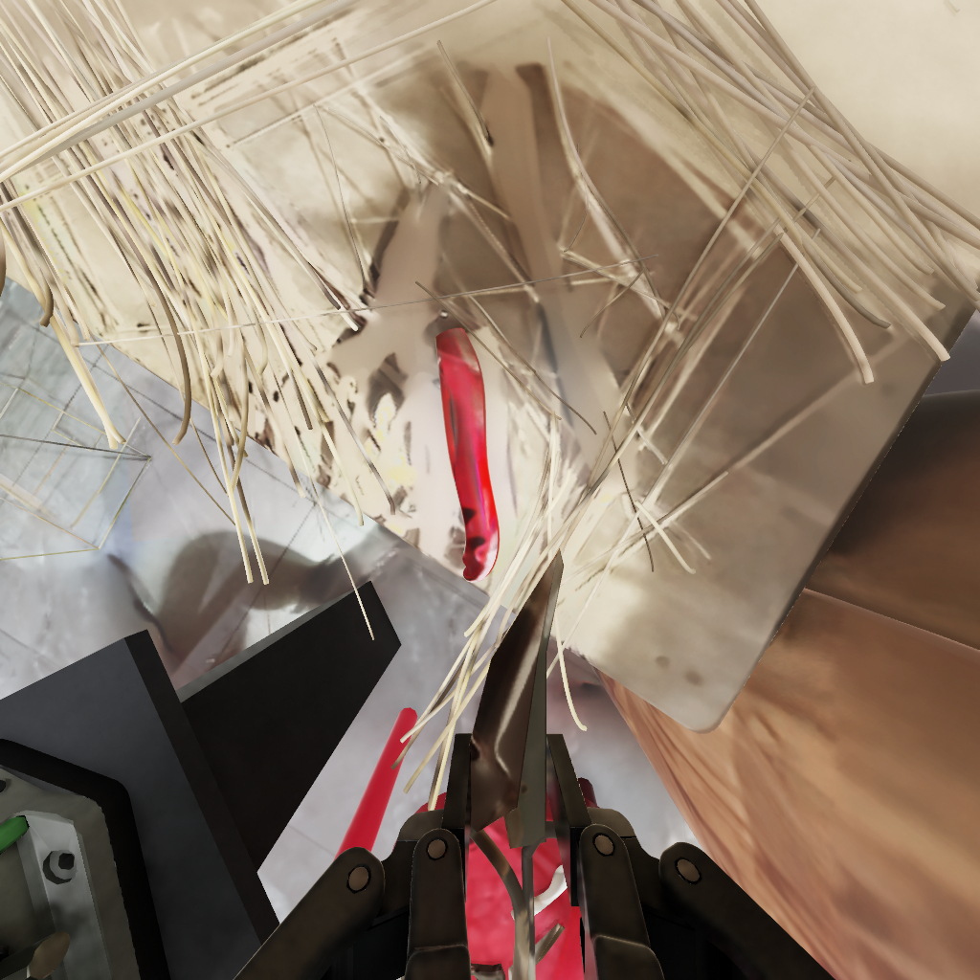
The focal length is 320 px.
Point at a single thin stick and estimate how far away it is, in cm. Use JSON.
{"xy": [56, 184], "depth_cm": 17.0}
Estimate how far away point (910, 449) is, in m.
0.270
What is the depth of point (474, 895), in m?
0.413
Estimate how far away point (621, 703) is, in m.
0.414
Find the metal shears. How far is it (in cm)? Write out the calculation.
Location: (510, 776)
Endpoints: (470, 762), (546, 764)
Size in the image = sqrt((546 - 470)^2 + (764 - 762)^2) = 76 px
Actual size ≈ 2.8 cm
Distance from the camera = focal length * actual size / size in the image = 320 * 2.8 / 76 = 11.8 cm
